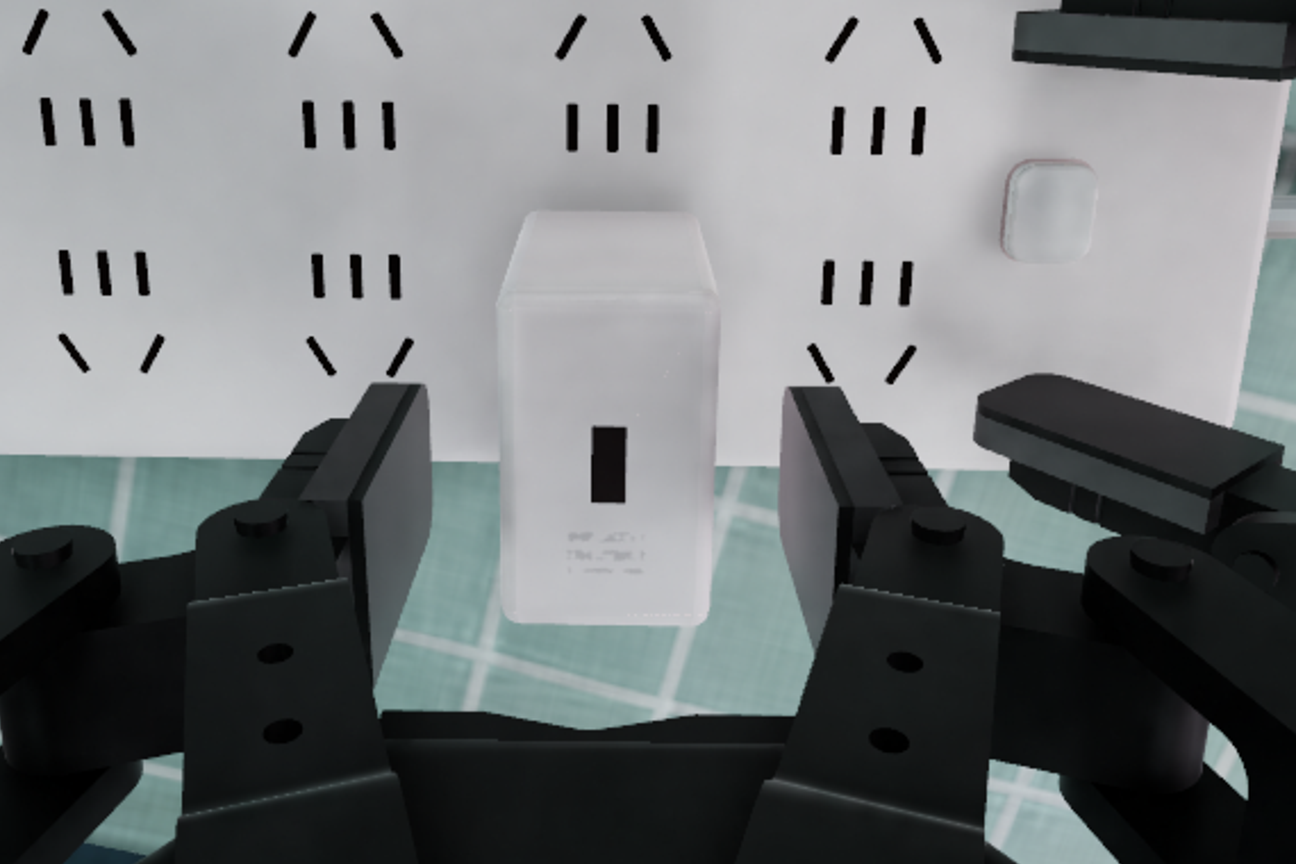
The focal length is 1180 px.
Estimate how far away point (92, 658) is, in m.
0.10
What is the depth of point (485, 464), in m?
0.23
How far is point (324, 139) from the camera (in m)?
0.19
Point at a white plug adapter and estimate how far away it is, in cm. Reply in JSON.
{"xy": [612, 385], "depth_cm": 14.9}
